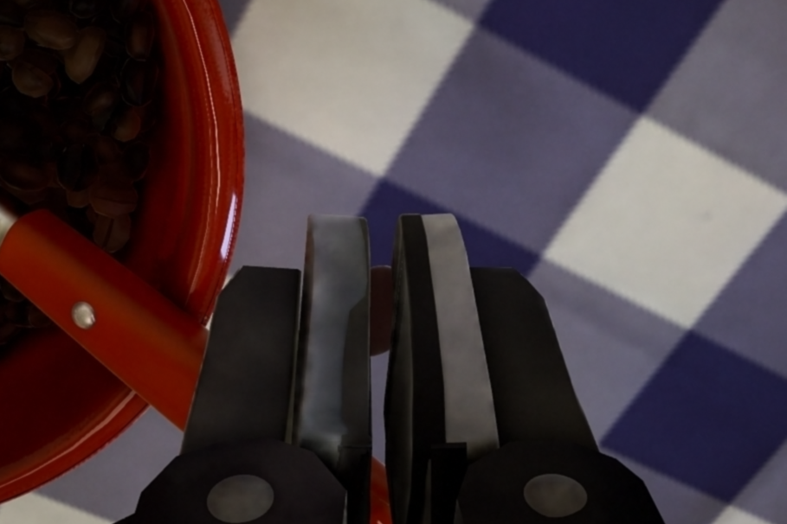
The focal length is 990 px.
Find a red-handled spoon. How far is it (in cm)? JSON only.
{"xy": [153, 361], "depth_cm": 16.6}
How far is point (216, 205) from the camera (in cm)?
16.4
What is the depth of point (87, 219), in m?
0.205
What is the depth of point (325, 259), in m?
0.088
